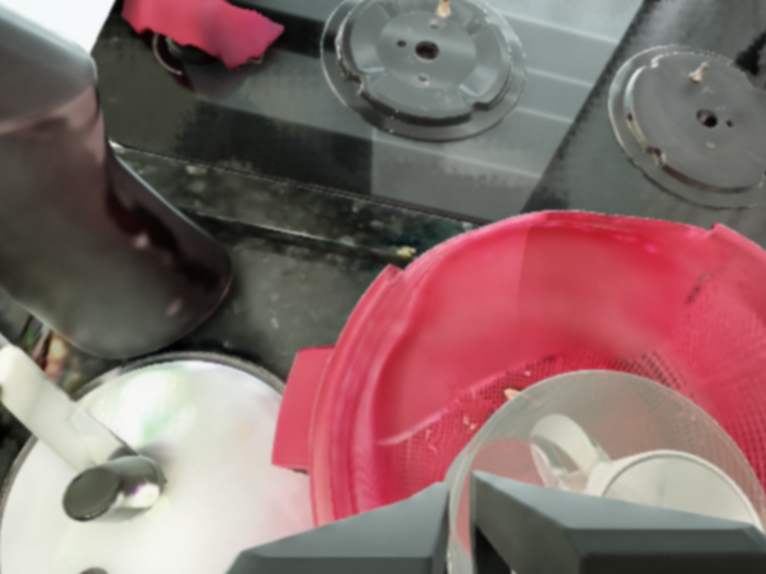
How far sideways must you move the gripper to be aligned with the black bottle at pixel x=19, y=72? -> Left: 0.120 metres.
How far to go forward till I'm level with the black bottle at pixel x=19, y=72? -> 0.030 metres.
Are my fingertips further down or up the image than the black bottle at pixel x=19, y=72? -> Down.
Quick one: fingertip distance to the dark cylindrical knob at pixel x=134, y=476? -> 0.179 metres.
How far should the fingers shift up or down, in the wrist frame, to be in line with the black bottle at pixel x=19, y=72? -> Up: 0.110 metres.
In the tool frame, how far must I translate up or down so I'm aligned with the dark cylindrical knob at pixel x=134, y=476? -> Down: 0.041 metres.
